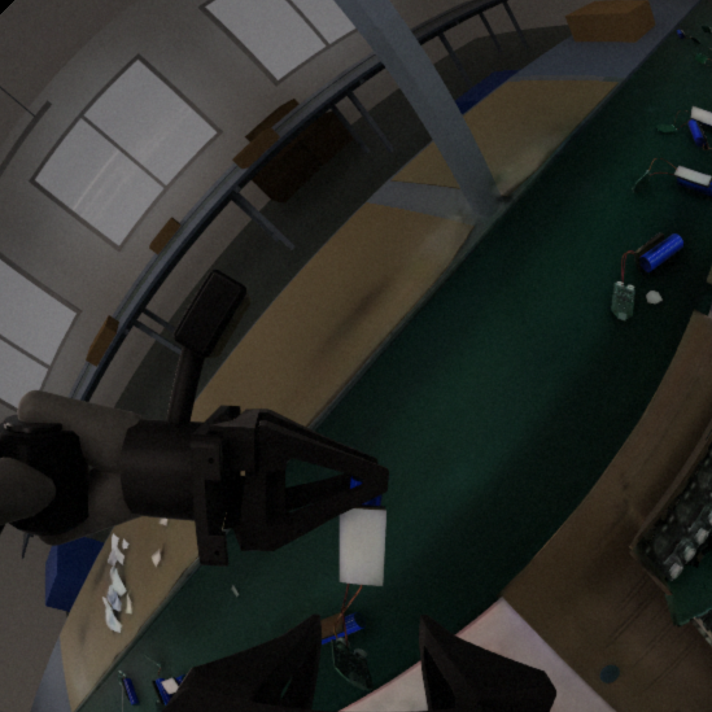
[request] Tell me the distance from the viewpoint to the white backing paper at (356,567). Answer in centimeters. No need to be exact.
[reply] 19
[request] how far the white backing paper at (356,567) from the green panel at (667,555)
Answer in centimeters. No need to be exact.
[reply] 20
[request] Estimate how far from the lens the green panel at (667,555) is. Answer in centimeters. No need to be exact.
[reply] 14
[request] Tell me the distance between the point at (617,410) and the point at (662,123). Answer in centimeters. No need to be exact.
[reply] 57
